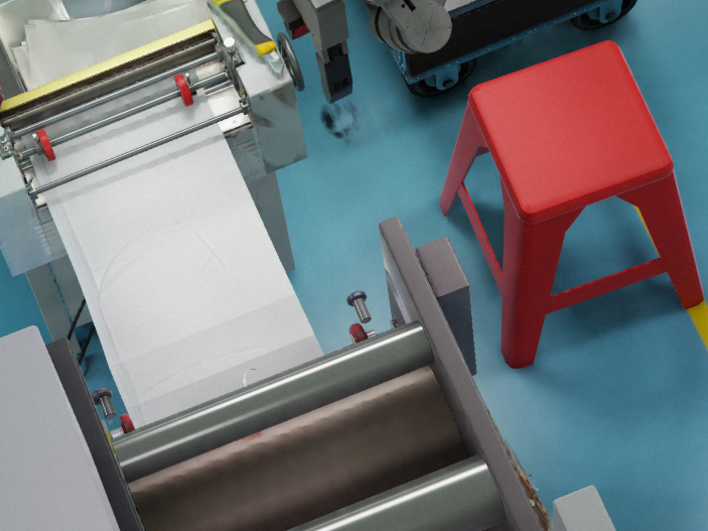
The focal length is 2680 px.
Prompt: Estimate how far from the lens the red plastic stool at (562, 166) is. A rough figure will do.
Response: 4.4m

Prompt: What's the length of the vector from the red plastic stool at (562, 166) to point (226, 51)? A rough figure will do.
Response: 0.6m

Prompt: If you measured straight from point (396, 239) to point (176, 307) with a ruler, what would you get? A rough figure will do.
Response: 0.6m

